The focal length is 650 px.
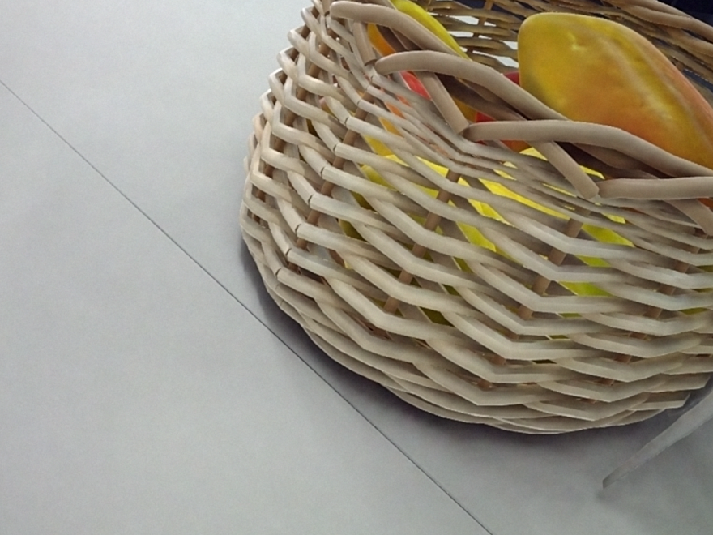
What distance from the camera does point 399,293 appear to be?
0.19 meters

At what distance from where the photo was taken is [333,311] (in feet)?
0.68

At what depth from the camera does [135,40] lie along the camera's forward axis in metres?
0.36

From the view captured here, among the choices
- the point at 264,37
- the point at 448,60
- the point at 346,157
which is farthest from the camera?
the point at 264,37

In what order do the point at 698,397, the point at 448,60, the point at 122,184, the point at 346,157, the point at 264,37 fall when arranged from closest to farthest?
the point at 448,60
the point at 346,157
the point at 698,397
the point at 122,184
the point at 264,37

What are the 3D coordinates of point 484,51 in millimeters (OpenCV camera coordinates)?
(66, -112, 337)

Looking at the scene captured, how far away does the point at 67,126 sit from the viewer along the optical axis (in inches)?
11.39

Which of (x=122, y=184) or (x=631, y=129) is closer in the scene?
(x=631, y=129)

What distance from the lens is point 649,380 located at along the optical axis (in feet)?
0.68

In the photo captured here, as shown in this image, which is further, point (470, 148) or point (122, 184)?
point (122, 184)

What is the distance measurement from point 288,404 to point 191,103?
7.36 inches

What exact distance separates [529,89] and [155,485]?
0.634ft

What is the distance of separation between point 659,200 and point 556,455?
0.331 ft

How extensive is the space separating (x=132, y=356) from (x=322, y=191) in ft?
0.26

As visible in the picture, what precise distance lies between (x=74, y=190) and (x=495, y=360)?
0.18 m

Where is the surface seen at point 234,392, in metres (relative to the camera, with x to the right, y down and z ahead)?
(-0.039, 0.040, 0.208)

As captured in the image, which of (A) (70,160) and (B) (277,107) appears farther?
(A) (70,160)

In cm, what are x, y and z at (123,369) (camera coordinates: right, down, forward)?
(-7.3, 3.2, 20.4)

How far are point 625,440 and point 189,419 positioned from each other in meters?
0.15

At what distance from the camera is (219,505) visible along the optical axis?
0.18 meters

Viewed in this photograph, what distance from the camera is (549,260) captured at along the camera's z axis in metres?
0.17

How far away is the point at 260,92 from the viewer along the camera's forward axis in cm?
35.8

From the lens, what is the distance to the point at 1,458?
0.17 m
